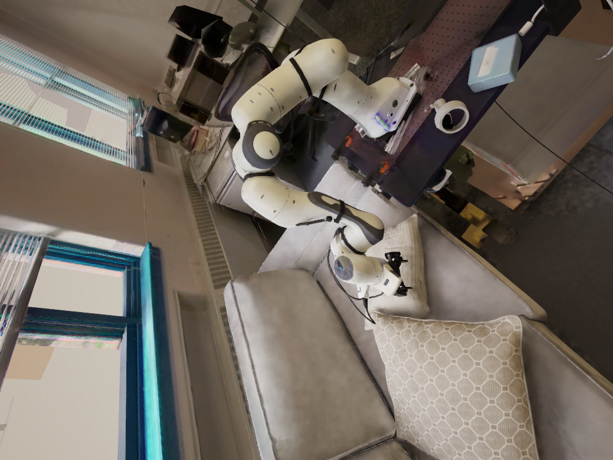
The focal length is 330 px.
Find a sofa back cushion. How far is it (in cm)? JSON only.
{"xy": [302, 421], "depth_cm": 113.6}
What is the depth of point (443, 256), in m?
1.271
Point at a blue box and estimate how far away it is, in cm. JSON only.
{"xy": [484, 72], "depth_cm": 92.1}
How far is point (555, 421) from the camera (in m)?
0.881
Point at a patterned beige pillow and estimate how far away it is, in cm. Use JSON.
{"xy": [475, 416], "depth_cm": 90.8}
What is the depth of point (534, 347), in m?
0.971
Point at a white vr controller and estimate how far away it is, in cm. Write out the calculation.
Position in the image: (439, 106)
Endpoints: (447, 102), (455, 132)
Apparent size = √((455 - 447)² + (132 - 102)²) = 31 px
Physical size ≈ 9.0 cm
Distance = focal length · physical size / apparent size = 330 · 9.0 / 31 = 95.8 cm
